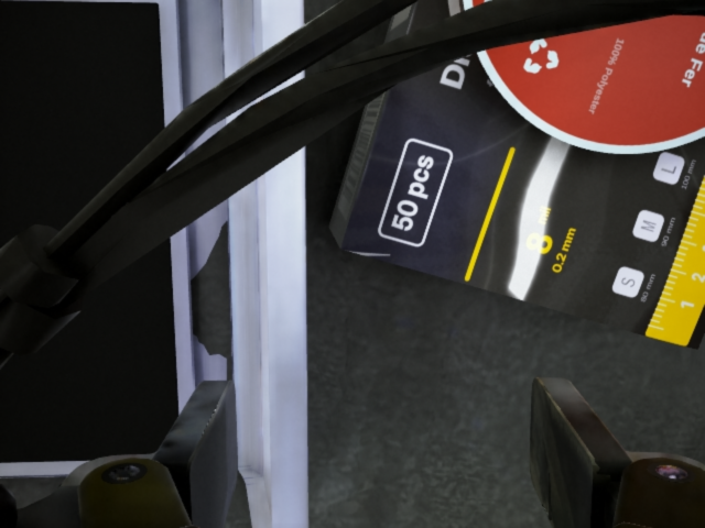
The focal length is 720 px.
Check if pixel column 384, row 64 is closer to camera than pixel column 641, row 376. (yes/no)
Answer:
Yes
Now find how far pixel column 46, row 20 is from pixel column 400, row 162. [mm] Leave out the unit.
Answer:
139
Along the viewing direction, how far away is pixel column 147, row 483? [mm] Leave out the unit.
Answer:
93
